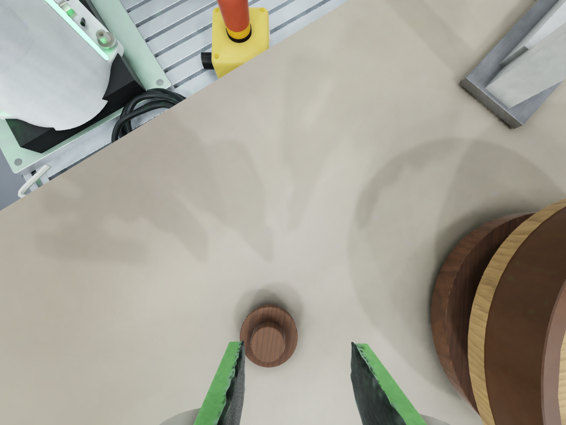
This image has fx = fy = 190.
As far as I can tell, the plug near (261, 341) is 11.7 cm from the camera.
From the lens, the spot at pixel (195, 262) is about 14.1 cm away.
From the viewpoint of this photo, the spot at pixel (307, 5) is 29.8 cm away.
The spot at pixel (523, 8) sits 15.6 cm from the camera.
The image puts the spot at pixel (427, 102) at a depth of 15.0 cm.
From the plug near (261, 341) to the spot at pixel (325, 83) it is 19.5 cm.
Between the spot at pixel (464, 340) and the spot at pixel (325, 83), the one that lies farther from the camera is the spot at pixel (325, 83).
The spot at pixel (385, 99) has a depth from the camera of 15.0 cm.
